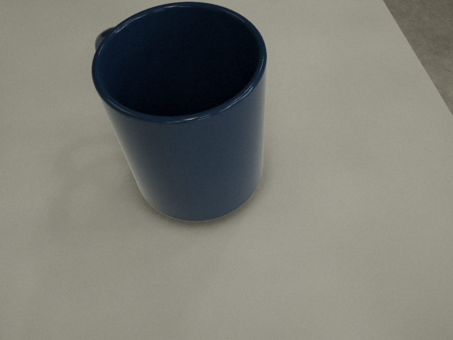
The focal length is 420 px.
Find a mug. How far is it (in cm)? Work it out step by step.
Location: (157, 70)
Edges: (154, 6), (241, 205)
Size in pixels = sqrt((241 - 154)**2 + (205 - 6)**2) = 217 px
Physical size ~ 11.5 cm
Depth = focal length * physical size / size in pixels = 420 * 11.5 / 217 = 22.3 cm
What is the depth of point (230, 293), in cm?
22.3
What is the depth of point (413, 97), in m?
0.293
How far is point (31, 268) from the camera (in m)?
0.237
